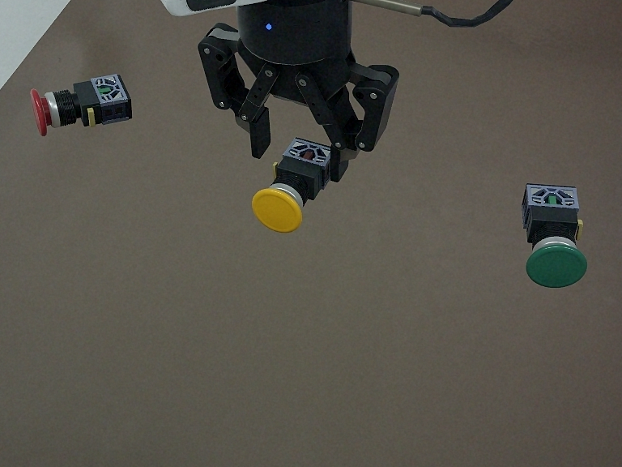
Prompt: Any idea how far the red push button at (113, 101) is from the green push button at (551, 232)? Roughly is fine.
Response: The distance is about 36 cm.

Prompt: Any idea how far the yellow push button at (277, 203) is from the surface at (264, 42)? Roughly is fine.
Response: The distance is about 13 cm.

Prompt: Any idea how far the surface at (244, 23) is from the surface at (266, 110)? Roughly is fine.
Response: The distance is about 12 cm.

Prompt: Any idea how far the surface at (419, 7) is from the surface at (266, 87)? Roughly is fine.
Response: The distance is about 13 cm.

